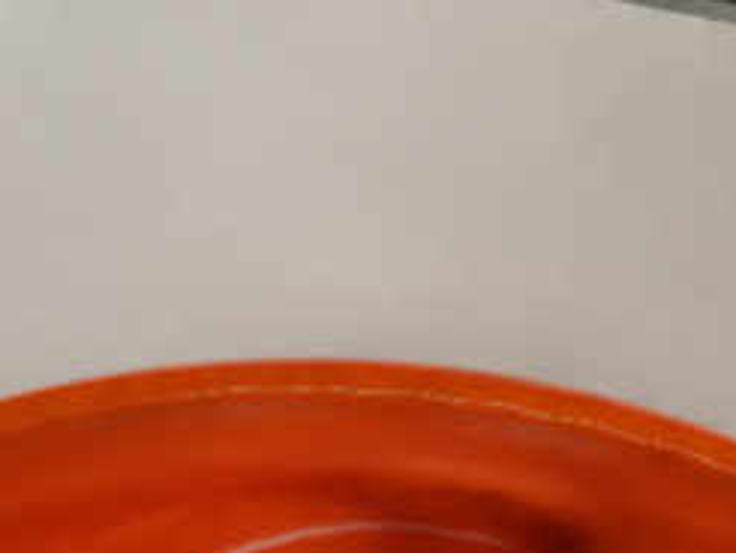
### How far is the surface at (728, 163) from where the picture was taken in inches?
5.7 inches.

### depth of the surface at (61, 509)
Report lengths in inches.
4.8 inches.

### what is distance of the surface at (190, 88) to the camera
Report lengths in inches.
6.0 inches.

